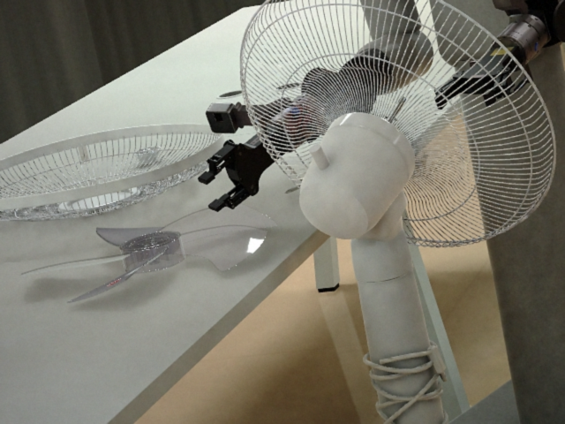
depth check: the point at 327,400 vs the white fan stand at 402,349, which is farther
The point at 327,400 is deeper.

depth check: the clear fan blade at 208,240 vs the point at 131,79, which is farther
The point at 131,79, it's more distant.

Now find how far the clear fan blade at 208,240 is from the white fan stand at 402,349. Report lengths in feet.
1.2 feet

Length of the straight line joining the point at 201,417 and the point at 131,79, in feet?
Just about 2.5 feet.

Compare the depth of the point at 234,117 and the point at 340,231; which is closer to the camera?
The closer one is the point at 340,231.

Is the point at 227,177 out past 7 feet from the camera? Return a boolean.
True

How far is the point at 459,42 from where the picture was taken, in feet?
Looks like 11.0 feet.

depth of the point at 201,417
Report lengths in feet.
15.9 feet, roughly.

